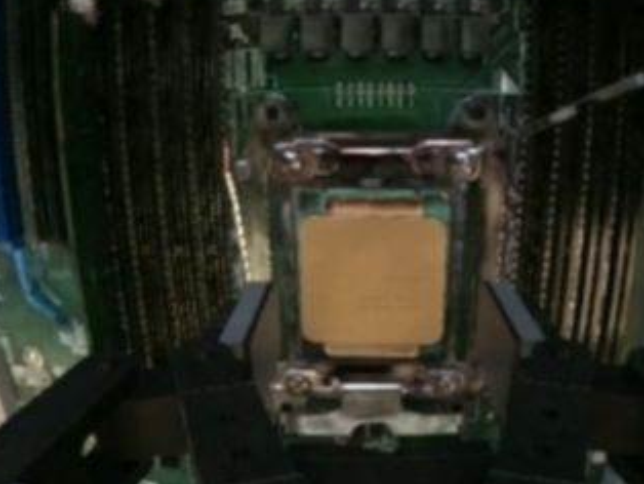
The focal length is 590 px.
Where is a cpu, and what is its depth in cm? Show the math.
Location: (390, 243)
Edge pixels: (297, 272), (446, 272)
Span in the image = 446 - 297 = 149 px
Real span ≈ 4.4 cm
Distance from the camera = focal length × real span / span in the image = 590 × 4.4 / 149 = 17.4 cm
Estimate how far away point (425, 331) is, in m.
0.176
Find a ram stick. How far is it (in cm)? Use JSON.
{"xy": [76, 70], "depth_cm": 14.4}
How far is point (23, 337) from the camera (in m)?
0.189
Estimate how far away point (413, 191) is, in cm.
16.9
